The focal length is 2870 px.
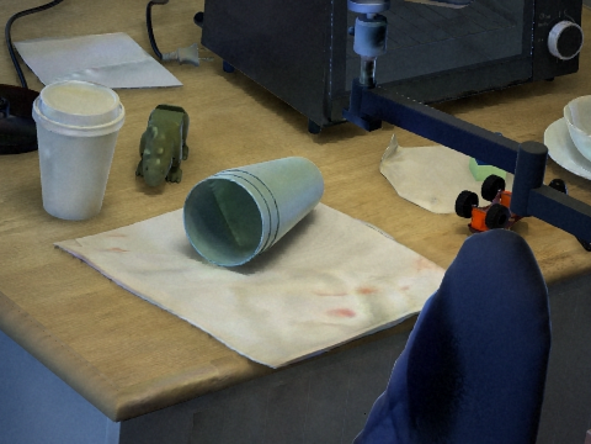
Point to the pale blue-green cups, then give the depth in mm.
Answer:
(237, 218), 2826 mm

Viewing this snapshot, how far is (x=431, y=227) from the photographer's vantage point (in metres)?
2.89

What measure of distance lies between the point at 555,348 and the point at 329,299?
335mm

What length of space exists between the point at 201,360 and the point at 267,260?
0.671ft

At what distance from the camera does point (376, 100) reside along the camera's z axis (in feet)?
7.92

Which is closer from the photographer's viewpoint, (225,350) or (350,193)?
(225,350)

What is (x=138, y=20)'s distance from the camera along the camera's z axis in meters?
3.27

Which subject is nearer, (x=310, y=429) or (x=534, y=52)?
(x=310, y=429)

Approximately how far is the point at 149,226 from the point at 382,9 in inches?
20.31

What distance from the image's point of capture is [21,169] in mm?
2911

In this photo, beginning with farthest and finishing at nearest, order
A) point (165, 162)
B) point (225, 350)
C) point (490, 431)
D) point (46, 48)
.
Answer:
point (46, 48) > point (165, 162) > point (225, 350) > point (490, 431)

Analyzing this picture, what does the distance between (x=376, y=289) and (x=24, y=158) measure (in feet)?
1.36

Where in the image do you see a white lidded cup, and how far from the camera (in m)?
(91, 158), 2.785 m

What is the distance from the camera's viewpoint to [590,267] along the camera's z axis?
287.6 centimetres

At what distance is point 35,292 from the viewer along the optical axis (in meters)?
2.69

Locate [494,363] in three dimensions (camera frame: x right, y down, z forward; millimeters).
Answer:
(163, 115, 2347)

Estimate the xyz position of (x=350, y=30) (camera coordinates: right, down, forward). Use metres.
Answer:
(0.046, -0.162, 2.425)

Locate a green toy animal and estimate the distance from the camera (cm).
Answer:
[159, 141], 289.1 cm

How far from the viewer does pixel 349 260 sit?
2.80 meters

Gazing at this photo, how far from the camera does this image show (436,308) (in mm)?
2390
